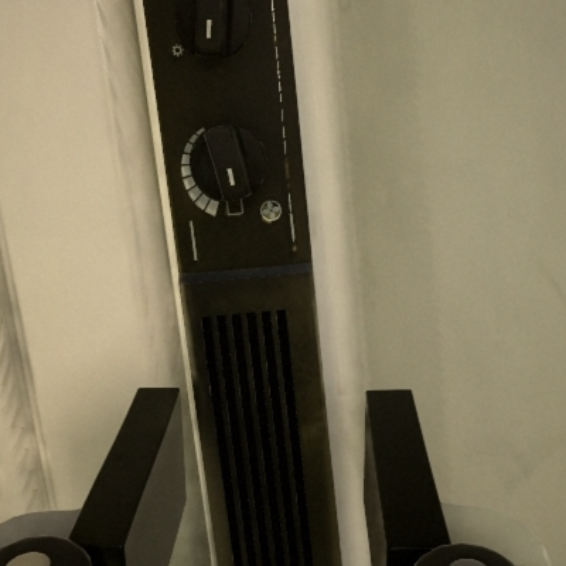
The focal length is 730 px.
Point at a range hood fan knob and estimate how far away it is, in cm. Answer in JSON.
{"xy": [229, 149], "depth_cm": 25.6}
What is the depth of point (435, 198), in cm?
21.7
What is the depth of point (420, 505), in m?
0.087
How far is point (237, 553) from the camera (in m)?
0.298
